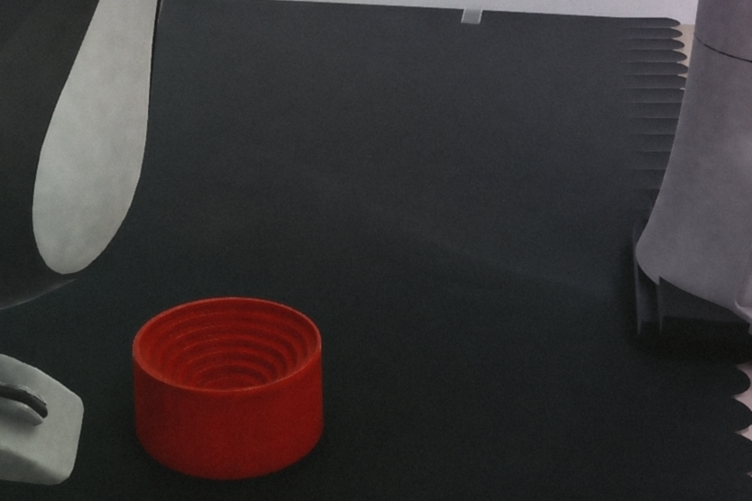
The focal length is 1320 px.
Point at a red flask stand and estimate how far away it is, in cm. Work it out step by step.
Position in the image: (221, 421)
Endpoints: (134, 391), (321, 385)
Span in the image = sqrt((321 - 134)^2 + (391 - 385)^2) = 187 px
Actual span: about 9.3 cm
Distance from the camera = focal length * actual span / span in the image = 1320 * 9.3 / 187 = 65.6 cm
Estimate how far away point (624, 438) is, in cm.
67.5
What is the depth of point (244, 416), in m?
0.629
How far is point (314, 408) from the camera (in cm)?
65.9
